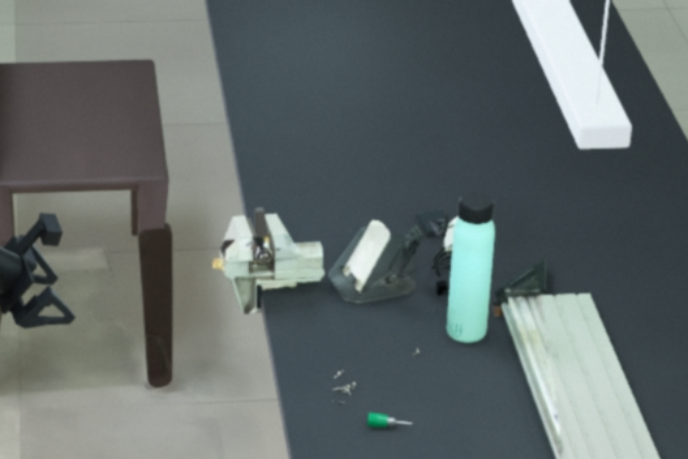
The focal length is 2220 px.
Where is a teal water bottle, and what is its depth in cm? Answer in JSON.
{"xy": [469, 252], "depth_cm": 322.1}
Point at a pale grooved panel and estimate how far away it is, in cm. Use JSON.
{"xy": [570, 400], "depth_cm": 315.5}
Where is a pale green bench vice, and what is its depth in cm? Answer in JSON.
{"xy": [261, 258], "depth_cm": 335.0}
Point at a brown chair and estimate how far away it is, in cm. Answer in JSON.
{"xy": [73, 125], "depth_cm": 455.5}
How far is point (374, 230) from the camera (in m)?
3.361
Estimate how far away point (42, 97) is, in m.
4.653
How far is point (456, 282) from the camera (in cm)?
325.9
